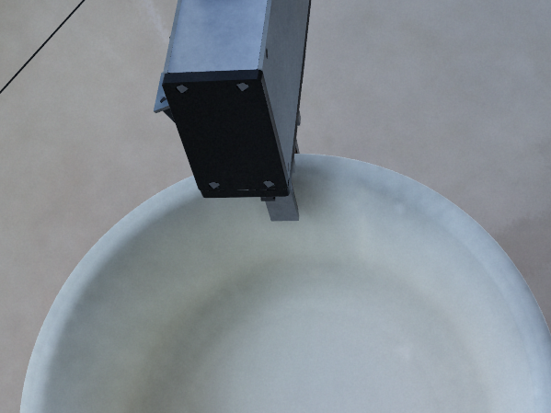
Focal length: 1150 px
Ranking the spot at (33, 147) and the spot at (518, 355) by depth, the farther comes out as the spot at (33, 147).
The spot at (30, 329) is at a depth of 91 centimetres.
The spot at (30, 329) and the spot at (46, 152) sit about 15 centimetres from each other.
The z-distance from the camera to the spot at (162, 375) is 73 centimetres.
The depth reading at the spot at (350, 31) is 95 centimetres.
